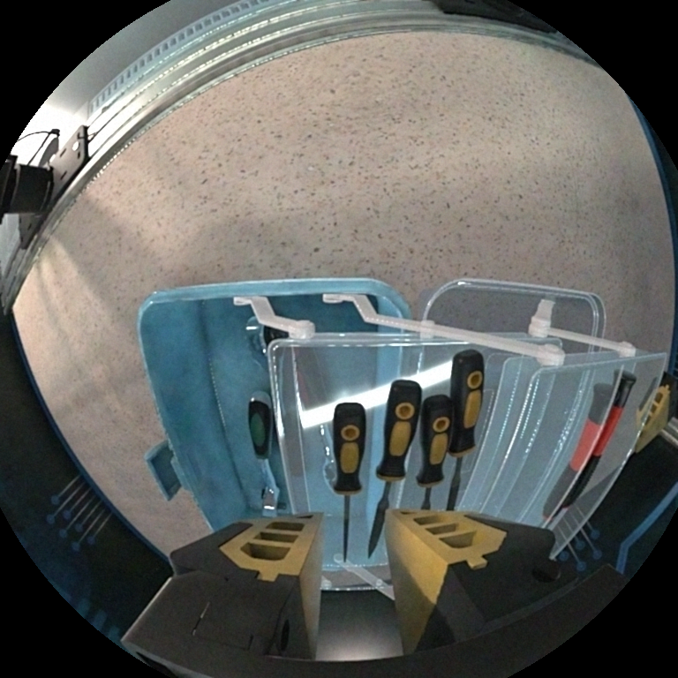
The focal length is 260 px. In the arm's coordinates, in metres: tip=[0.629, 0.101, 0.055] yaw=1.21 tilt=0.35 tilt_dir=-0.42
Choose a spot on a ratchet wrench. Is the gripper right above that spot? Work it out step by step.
Ratchet wrench: pixel (261, 405)
Spot straight below the gripper: (353, 466)
Error right in the image ≈ -0.067 m
Error up in the image ≈ -0.006 m, ignoring height (the point only appears above the landing spot because of the viewpoint)
Image right, in the arm's axes = (cos(yaw), sin(yaw)) = (cos(1.21), sin(1.21)) = (0.353, 0.936)
Image up, in the arm's axes = (-sin(yaw), cos(yaw)) = (-0.936, 0.353)
Move = error right · image right + error up · image up = -0.067 · (0.353, 0.936) + (-0.006) · (-0.936, 0.353) = (-0.018, -0.065) m
New position = tip + move = (0.629, 0.101) + (-0.018, -0.065) = (0.611, 0.036) m
Length of the move = √((-0.018)² + (-0.065)²) = 0.067 m
Lined up (within 0.02 m)? 0.067 ≥ 0.02, so no
